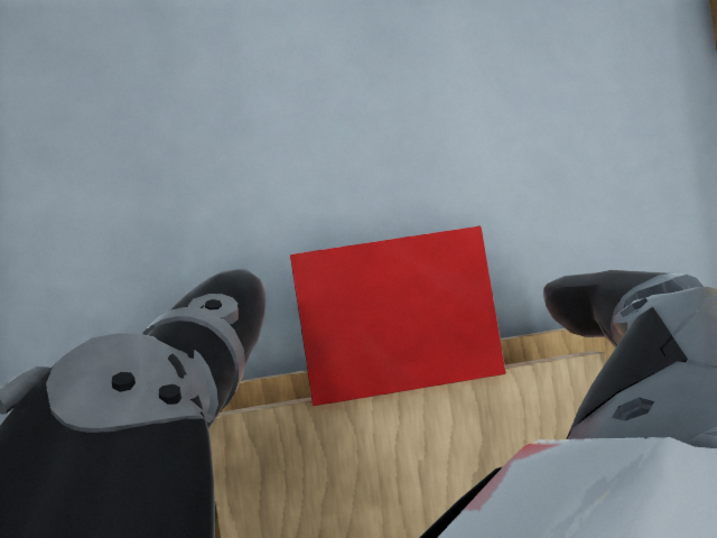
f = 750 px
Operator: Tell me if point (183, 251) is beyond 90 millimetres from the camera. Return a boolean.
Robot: True
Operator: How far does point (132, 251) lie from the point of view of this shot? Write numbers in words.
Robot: One hundred ninety-one millimetres
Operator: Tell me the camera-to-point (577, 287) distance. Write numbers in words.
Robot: One hundred twenty-nine millimetres
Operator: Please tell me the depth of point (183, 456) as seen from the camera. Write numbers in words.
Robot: Ninety-two millimetres
